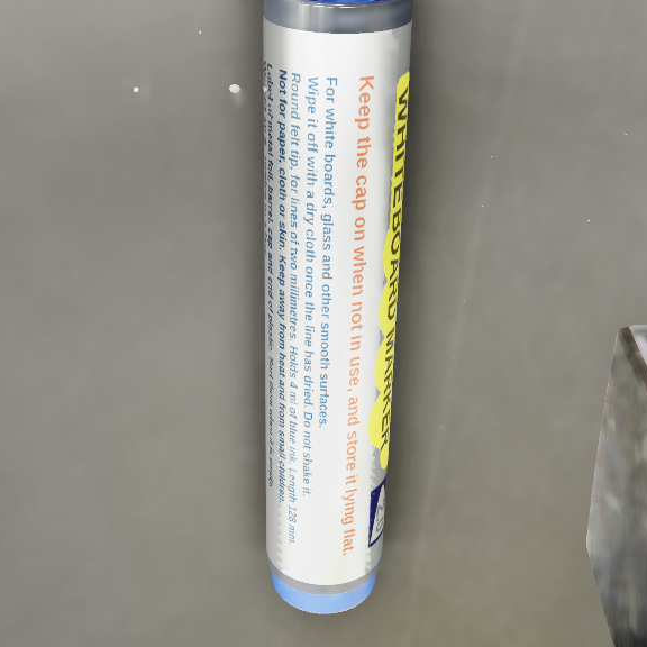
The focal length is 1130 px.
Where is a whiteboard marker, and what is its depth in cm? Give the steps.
Pixel: (322, 257)
Edges: (265, 306), (396, 306)
Size in the image = 396 − 265 = 131 px
Physical size ≈ 1.7 cm
Distance from the camera = focal length × physical size / size in the image = 1130 × 1.7 / 131 = 14.7 cm
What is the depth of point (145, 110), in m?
0.152
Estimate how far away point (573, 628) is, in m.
0.196
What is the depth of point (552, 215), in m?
0.159
